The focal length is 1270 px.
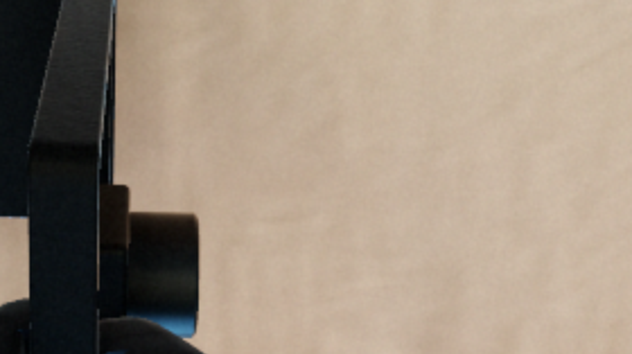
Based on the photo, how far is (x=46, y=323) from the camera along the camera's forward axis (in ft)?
0.364

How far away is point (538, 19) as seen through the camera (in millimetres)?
204

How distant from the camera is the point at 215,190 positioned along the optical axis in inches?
8.28

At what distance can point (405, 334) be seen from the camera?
226 millimetres

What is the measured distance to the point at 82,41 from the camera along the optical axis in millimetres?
131

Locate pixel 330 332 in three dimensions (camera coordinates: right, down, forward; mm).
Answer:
(2, 27, 224)

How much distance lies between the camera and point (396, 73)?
0.205 metres

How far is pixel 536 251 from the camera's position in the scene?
22.1cm

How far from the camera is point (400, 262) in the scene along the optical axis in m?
0.220

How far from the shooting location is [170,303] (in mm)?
128

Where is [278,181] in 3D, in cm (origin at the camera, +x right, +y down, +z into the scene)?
(-0.6, 0.1, 21.1)

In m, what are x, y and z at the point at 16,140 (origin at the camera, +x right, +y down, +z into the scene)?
(-0.042, -0.005, 0.176)
